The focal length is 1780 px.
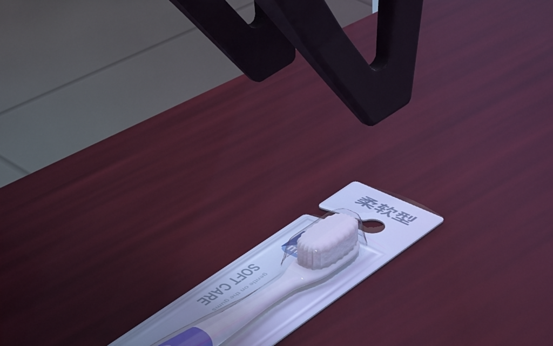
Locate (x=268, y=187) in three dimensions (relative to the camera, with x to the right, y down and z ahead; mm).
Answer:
(-3, 5, 646)

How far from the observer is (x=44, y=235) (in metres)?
0.62

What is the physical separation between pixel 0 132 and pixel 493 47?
4.847ft

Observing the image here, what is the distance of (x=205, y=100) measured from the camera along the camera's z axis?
701 millimetres

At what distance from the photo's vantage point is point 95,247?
0.61 metres

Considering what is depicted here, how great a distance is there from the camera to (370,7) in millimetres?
2428

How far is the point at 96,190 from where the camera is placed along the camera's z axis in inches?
25.41

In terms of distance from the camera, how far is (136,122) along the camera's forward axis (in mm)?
2169

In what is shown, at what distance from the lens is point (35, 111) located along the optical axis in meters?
2.20

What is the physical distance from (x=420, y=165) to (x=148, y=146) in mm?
103

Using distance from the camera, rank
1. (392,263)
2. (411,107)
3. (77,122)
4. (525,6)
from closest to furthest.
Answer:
(392,263)
(411,107)
(525,6)
(77,122)

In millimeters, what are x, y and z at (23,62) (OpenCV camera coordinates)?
(-327, -142, 2303)

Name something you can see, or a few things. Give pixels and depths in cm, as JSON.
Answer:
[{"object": "purple toothbrush packet", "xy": [350, 250], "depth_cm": 59.5}]

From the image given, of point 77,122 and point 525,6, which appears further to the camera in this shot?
point 77,122

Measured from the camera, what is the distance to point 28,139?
2137 mm

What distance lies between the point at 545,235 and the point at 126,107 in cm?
161.0

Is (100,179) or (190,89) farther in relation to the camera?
(190,89)

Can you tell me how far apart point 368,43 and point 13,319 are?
227mm
